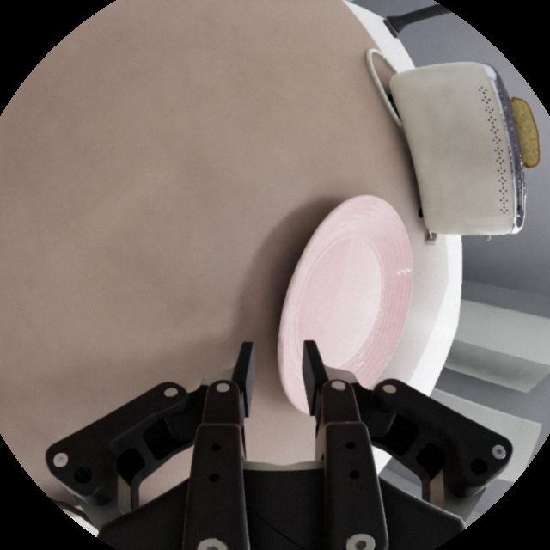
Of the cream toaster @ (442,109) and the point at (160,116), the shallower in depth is the point at (160,116).
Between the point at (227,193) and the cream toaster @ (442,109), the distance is eleven inches.
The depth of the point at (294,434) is seven inches.
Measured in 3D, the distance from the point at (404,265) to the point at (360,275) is three inches.
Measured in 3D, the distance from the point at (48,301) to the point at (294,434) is nine inches.
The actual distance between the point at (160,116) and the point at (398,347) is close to sixteen inches.
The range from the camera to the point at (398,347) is twelve inches.
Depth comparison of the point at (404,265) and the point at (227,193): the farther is the point at (404,265).
